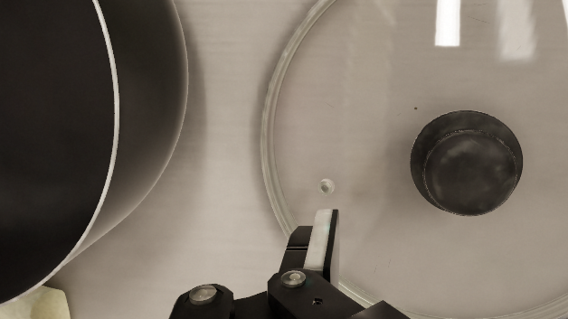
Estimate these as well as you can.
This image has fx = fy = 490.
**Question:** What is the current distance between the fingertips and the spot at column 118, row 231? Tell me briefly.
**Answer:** 0.274 metres from the fingertips.

